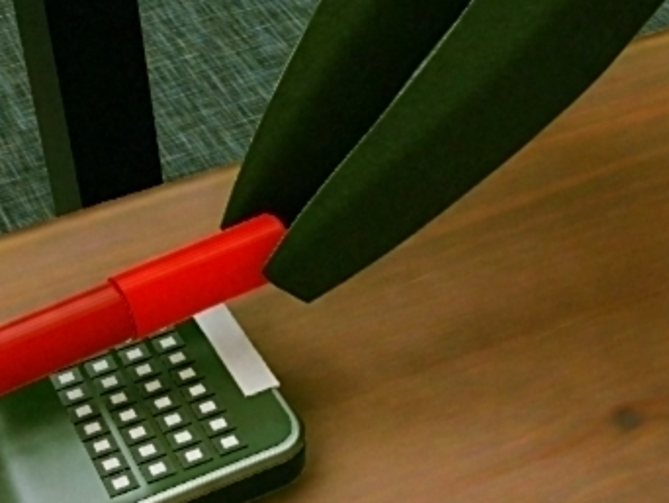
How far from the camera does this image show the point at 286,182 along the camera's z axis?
289mm

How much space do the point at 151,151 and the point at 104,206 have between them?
0.48m

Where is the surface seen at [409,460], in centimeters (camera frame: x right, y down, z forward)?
(1.4, 4.1, 28.2)

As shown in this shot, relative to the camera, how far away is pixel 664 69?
38.5cm

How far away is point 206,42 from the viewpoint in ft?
6.04

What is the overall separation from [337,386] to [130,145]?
534 millimetres

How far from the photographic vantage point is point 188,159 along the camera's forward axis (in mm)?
1643

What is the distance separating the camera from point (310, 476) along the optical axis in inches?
11.01

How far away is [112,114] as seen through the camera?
31.30 inches

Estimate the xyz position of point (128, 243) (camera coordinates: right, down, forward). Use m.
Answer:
(-0.048, -0.002, 0.338)

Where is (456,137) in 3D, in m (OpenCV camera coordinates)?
(0.022, -0.020, 0.263)

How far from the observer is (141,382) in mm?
284

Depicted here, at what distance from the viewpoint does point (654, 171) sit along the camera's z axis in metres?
0.35

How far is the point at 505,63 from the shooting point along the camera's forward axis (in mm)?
256
